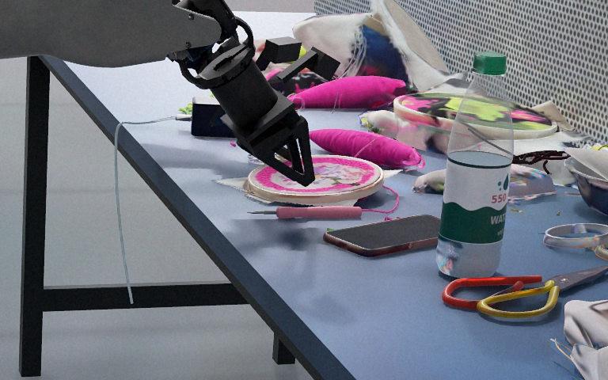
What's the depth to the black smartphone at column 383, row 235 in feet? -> 5.8ft.
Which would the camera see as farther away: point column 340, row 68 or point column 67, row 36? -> Point column 340, row 68.
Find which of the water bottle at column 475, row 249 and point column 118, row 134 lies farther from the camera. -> Point column 118, row 134.
